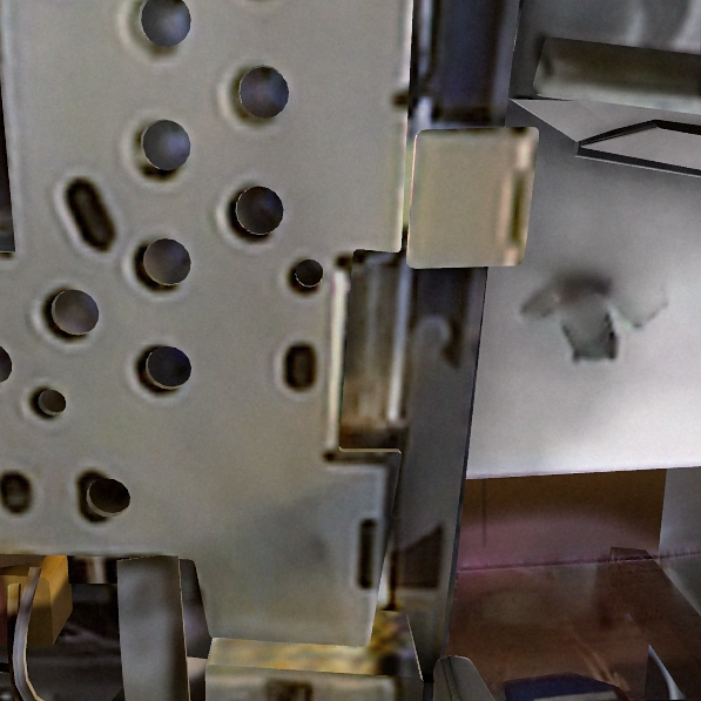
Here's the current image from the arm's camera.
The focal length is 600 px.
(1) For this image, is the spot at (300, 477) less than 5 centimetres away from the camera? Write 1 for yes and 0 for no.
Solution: 0
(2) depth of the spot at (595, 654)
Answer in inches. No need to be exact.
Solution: 35 inches
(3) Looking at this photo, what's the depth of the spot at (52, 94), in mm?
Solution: 63 millimetres
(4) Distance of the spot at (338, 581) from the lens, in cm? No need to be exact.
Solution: 8 centimetres
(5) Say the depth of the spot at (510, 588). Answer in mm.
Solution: 857 millimetres
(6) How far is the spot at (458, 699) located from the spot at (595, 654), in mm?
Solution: 953 millimetres
